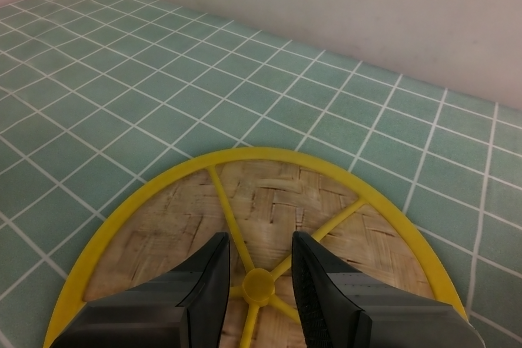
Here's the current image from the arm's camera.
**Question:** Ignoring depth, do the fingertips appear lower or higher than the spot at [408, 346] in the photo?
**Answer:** higher

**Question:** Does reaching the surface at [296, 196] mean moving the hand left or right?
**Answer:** right

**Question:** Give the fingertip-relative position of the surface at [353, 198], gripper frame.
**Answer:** right by 2.6 inches; up by 0.0 inches; forward by 2.5 inches

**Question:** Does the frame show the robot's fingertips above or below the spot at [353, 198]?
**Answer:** below

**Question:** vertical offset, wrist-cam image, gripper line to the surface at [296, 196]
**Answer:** up by 0.2 inches

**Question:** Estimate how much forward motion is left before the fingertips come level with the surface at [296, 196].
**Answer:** about 2.1 inches

